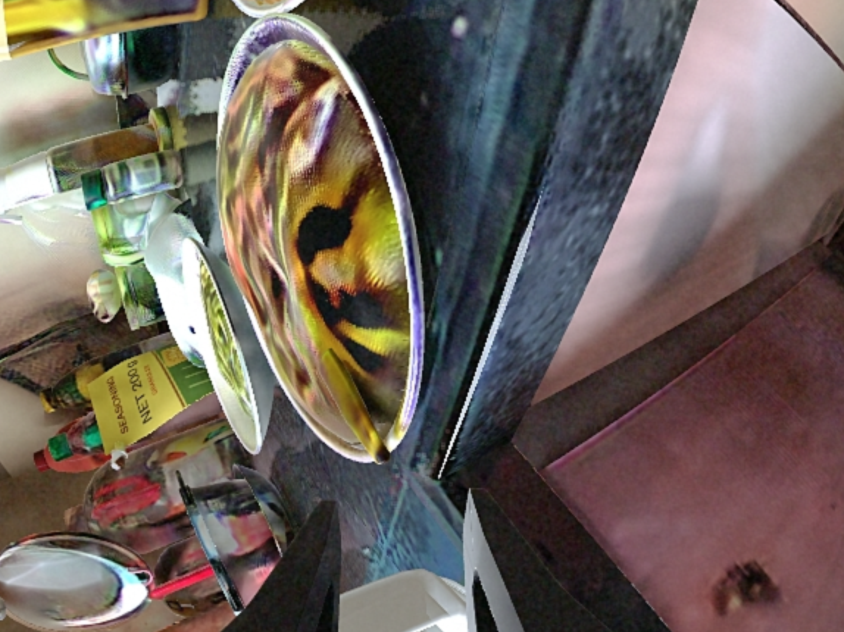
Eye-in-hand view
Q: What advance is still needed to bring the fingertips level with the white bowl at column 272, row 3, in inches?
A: 4.7in.
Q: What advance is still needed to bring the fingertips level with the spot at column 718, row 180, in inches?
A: 5.4in.
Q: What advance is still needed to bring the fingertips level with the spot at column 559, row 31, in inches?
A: 1.9in.
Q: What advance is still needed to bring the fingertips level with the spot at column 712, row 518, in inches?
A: 2.9in.
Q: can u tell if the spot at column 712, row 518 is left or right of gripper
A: Right.
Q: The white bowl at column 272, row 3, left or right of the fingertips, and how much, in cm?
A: 4.3cm to the left.
